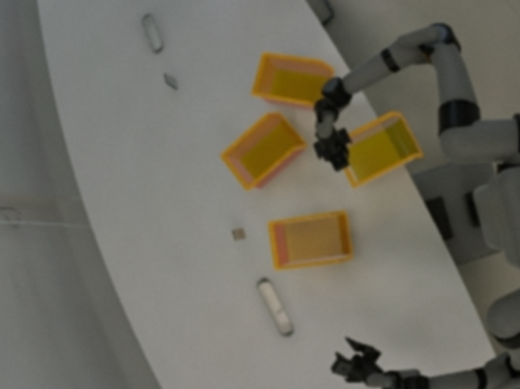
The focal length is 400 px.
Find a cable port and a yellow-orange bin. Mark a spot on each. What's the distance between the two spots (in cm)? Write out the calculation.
Cable port: pixel (281, 316), depth: about 128.1 cm
Yellow-orange bin: pixel (387, 154), depth: about 122.3 cm
Offset in the image plane: about 63.6 cm
Depth offset = 128.1 - 122.3 = 5.8 cm
Distance = sqrt(offset in the image plane^2 + depth offset^2) = sqrt(63.6^2 + 5.8^2) = 63.9 cm
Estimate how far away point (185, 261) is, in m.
1.38
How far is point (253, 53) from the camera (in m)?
1.37
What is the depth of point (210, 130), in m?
1.39
